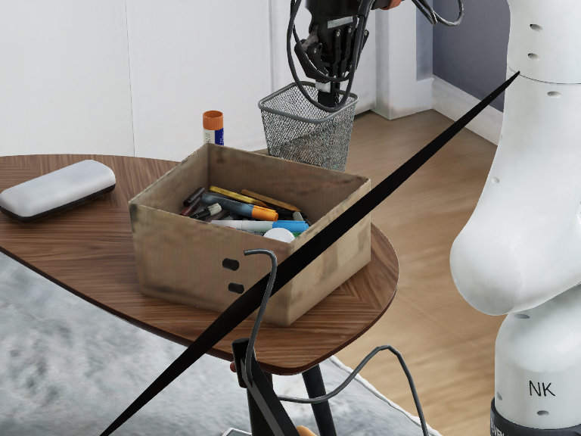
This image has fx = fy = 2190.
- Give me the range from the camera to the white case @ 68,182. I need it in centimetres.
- About 278 centimetres.
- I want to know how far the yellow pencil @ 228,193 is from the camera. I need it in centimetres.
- About 270 centimetres.
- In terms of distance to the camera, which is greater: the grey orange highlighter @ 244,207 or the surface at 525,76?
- The grey orange highlighter @ 244,207.
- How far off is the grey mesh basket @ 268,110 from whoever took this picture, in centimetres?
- About 267 centimetres.
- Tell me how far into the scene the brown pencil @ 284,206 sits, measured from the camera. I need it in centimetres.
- About 268 centimetres.
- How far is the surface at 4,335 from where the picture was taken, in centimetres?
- About 351 centimetres.
